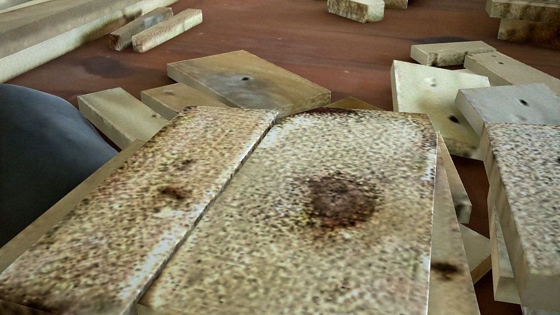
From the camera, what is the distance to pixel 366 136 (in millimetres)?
157

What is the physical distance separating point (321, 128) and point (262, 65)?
14.7 centimetres

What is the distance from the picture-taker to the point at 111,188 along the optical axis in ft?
0.431

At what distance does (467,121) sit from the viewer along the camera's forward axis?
9.01 inches

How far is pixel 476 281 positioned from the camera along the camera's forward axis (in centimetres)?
16.0

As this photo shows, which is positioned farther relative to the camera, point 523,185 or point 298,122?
point 298,122

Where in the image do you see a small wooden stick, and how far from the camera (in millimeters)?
(165, 28), 365 millimeters

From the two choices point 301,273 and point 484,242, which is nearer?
point 301,273

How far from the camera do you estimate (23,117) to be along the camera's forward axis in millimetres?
222

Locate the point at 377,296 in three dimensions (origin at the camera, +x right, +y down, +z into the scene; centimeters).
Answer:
(1.7, 2.5, 10.0)

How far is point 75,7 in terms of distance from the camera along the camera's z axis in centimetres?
34.3

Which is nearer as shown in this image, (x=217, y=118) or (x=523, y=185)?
(x=523, y=185)

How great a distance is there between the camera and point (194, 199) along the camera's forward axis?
12.8 centimetres

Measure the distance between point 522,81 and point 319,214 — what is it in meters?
0.202

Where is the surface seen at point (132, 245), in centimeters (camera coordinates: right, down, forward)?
(-3.0, 1.8, 11.3)

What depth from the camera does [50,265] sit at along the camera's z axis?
4.22 inches

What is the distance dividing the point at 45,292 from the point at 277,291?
0.137ft

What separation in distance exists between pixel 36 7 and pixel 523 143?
0.976 ft
